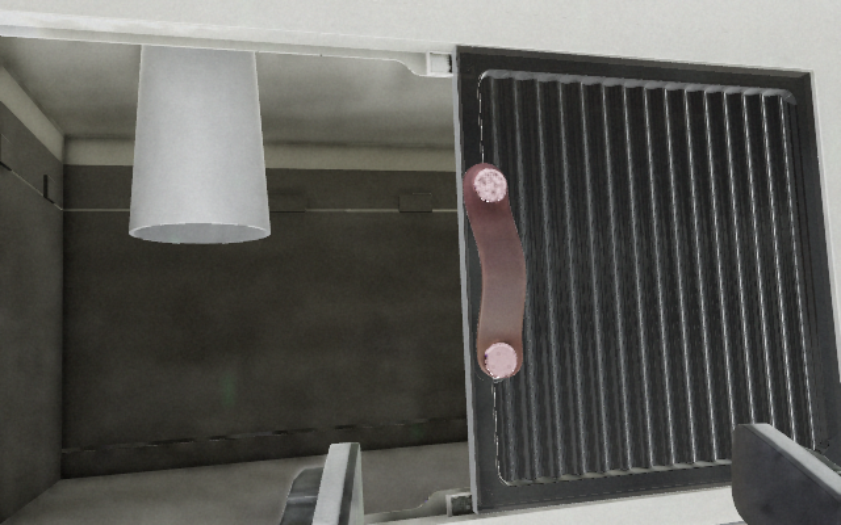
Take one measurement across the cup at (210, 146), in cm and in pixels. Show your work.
Real span ≈ 5.8 cm
Opposite edges: (135, 142), (262, 150)
Span in pixels = √((262 − 135)² + (150 − 142)²) = 127 px
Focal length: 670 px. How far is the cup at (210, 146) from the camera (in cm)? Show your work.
Distance = focal length × real span ÷ span in pixels = 670 × 5.8 ÷ 127 = 30.6 cm
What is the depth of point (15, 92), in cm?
40.9
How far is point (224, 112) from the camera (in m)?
0.312
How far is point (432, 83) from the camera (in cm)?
45.0
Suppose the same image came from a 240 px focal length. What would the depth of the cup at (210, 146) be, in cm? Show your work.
Distance = focal length × real span ÷ span in pixels = 240 × 5.8 ÷ 127 = 11.0 cm
